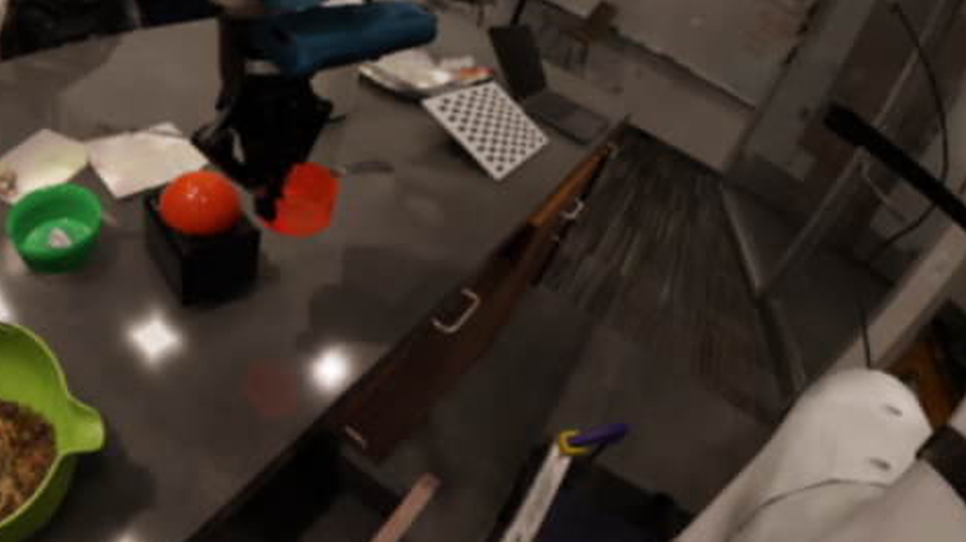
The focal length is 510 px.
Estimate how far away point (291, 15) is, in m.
0.26
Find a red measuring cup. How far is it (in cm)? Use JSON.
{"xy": [305, 181], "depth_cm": 46.8}
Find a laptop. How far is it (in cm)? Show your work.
Position in the image: (578, 119)
Opposite edges: (490, 26), (587, 141)
Span in the image = sqrt((587 - 490)^2 + (141 - 26)^2) = 150 px
Actual span: about 38.6 cm
Depth = focal length * actual span / span in the image = 510 * 38.6 / 150 = 131.2 cm
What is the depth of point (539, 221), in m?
0.95
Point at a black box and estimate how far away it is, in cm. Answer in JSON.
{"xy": [189, 219], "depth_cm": 44.7}
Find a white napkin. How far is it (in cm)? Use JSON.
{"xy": [150, 156], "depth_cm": 64.2}
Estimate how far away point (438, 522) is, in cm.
125.2
